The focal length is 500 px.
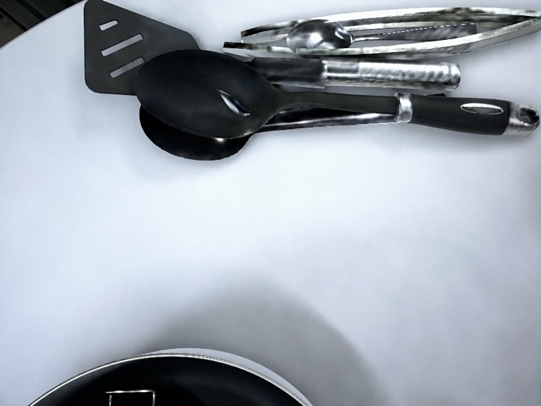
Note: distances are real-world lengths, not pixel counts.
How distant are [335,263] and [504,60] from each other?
245 millimetres

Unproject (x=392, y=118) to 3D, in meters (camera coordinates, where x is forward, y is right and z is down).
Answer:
(0.437, 0.107, -0.074)

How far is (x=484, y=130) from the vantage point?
41.9 centimetres

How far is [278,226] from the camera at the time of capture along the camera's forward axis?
0.42 metres

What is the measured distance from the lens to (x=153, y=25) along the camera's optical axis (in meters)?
0.42

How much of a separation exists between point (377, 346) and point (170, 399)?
6.48 inches

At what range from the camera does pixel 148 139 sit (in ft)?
1.41

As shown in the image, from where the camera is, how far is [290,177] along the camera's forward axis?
1.395 feet

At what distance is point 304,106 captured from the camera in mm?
407

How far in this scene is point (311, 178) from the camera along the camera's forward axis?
1.396 feet

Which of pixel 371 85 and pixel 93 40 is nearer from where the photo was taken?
pixel 93 40

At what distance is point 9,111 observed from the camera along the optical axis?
431 millimetres

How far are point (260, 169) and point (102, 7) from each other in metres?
0.18

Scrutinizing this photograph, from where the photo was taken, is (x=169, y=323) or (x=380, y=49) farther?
(x=380, y=49)

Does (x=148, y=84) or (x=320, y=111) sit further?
(x=320, y=111)

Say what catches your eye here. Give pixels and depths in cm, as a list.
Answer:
- kitchen utensils (163, 43): 42.2 cm
- steel spoon (312, 33): 44.0 cm

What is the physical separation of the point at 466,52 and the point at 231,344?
1.075ft

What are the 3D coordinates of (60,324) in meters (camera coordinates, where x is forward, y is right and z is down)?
(0.393, -0.165, 0.095)
